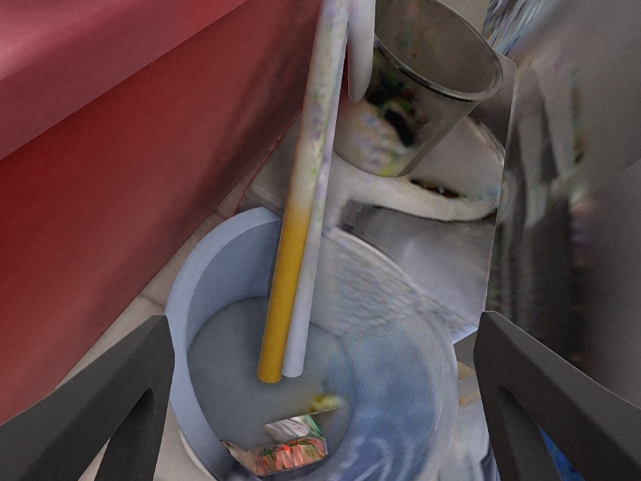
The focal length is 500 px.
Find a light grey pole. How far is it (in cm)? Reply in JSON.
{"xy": [291, 361], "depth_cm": 56.1}
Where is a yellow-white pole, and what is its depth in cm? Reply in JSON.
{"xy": [333, 22], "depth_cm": 45.3}
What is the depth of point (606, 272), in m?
0.648
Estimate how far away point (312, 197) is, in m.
0.507
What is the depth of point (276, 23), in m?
0.503
